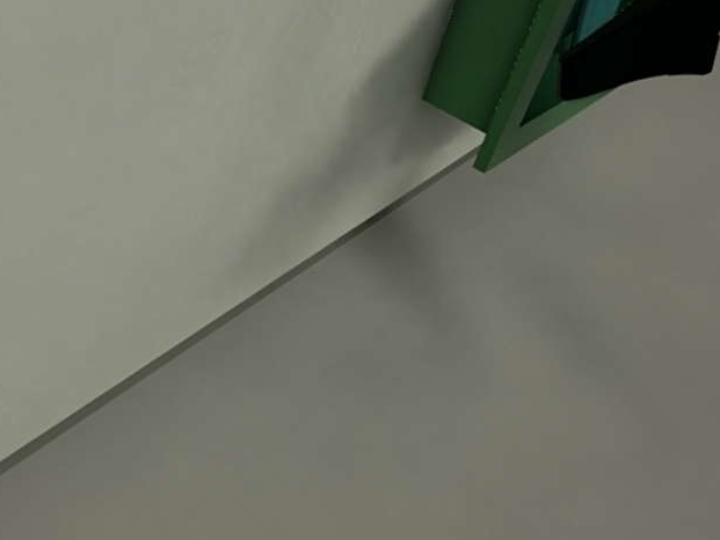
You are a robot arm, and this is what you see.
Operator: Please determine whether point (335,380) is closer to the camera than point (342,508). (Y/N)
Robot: N
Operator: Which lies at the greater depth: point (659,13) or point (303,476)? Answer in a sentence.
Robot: Of point (659,13) and point (303,476), the camera is farther from point (303,476).
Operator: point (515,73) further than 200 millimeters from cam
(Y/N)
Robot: Y
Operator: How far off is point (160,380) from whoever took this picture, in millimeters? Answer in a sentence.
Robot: Along the camera's viewing axis, point (160,380) is 355 millimeters out.
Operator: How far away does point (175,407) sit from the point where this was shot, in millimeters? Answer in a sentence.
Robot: Measured from the camera, point (175,407) is 346 millimeters away.
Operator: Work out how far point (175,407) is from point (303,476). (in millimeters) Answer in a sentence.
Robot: Point (303,476) lies at a distance from point (175,407) of about 71 millimeters.
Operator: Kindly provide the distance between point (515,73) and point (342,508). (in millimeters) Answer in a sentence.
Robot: A straight line from point (515,73) to point (342,508) would be 227 millimeters long.
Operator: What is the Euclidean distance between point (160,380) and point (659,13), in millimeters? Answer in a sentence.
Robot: The segment joining point (160,380) and point (659,13) has a length of 277 millimeters.
